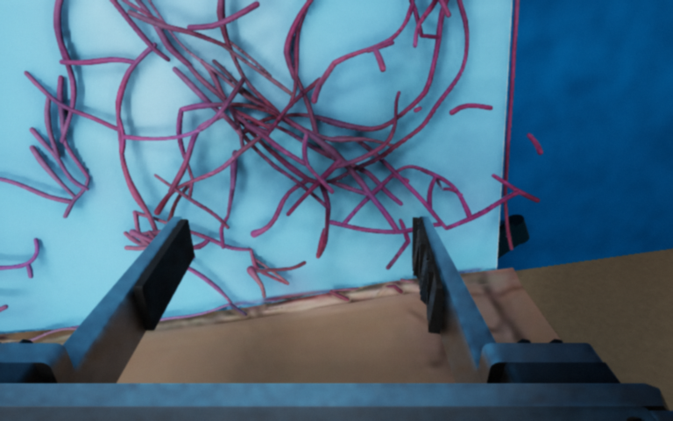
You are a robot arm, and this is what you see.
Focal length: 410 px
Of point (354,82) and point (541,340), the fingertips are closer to point (354,82).
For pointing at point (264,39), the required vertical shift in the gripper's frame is up.
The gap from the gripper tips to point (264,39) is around 10.4 cm.
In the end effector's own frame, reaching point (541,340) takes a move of 12.9 cm to the right, 7.5 cm down and 1.5 cm forward.
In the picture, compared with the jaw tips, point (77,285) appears lower.
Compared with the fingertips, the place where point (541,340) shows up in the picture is lower.
